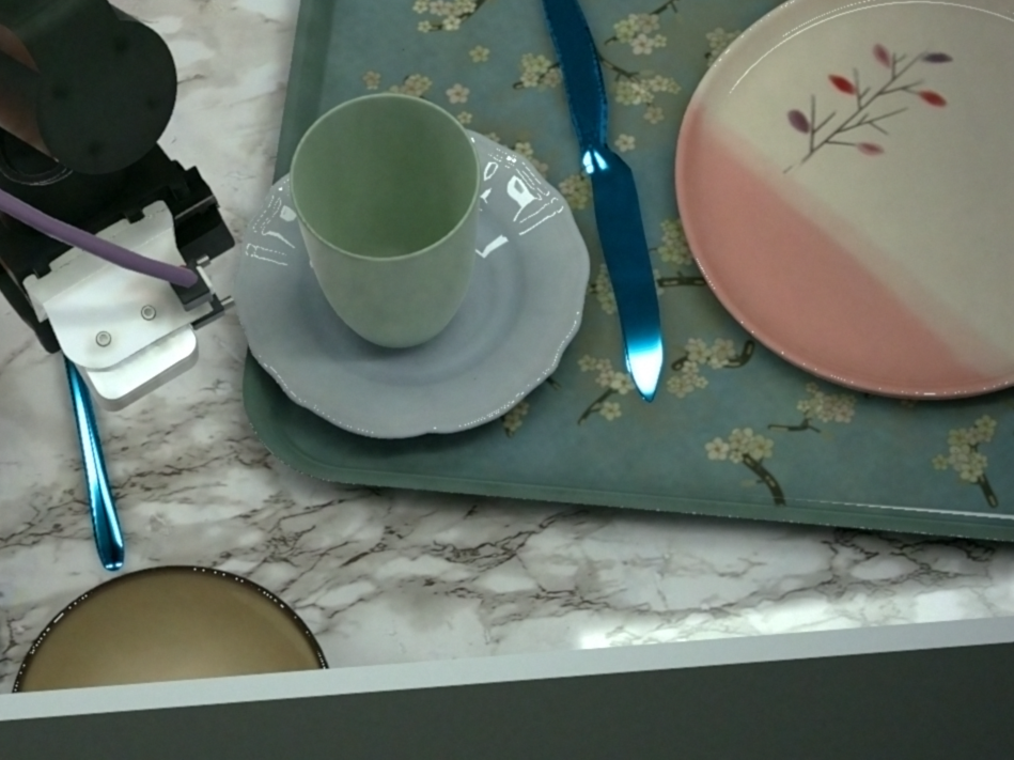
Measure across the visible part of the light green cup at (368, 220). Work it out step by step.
Physical span: about 7.3 cm
Endpoints: (298, 220), (478, 220)
Apparent span = 478 - 298 = 180 px
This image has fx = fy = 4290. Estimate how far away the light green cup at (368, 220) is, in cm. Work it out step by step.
Depth = focal length * physical span / apparent span = 4290 * 7.3 / 180 = 174.0 cm
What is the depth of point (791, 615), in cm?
176.6
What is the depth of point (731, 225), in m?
1.836
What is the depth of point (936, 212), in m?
1.833
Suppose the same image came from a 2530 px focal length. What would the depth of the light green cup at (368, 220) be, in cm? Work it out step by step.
Depth = focal length * physical span / apparent span = 2530 * 7.3 / 180 = 102.6 cm
